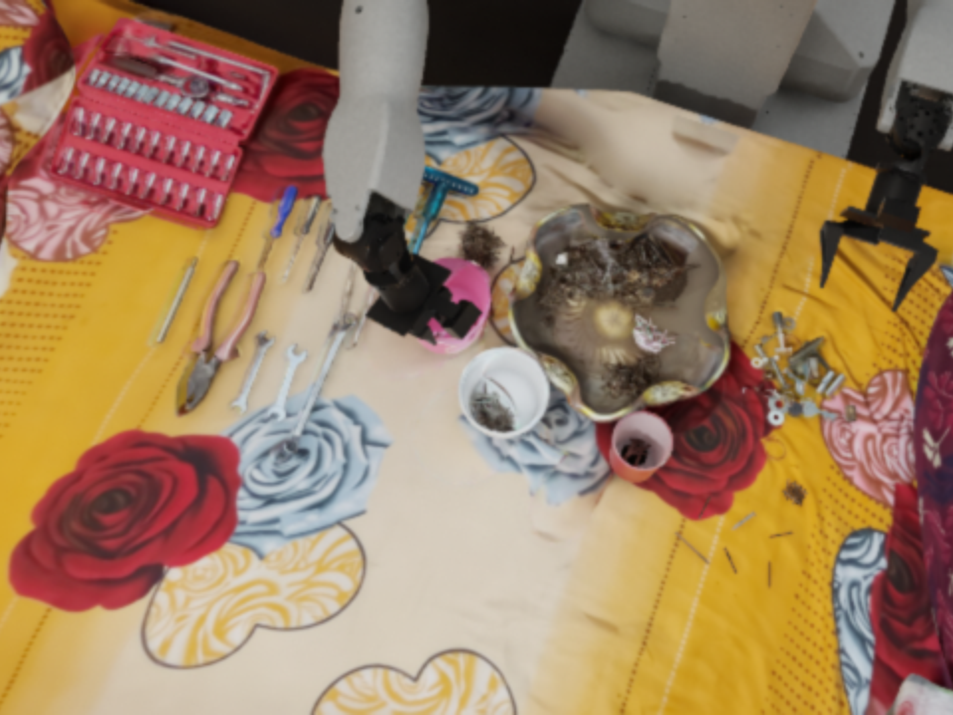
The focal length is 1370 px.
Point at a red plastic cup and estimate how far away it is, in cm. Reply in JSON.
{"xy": [626, 429], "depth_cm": 177.3}
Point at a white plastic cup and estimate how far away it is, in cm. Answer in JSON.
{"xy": [515, 378], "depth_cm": 183.1}
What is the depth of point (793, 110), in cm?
227.5
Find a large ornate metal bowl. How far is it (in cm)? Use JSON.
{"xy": [612, 326], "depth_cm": 186.0}
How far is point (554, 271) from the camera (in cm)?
188.0
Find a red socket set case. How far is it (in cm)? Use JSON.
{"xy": [167, 136], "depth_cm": 189.1}
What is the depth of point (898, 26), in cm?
262.0
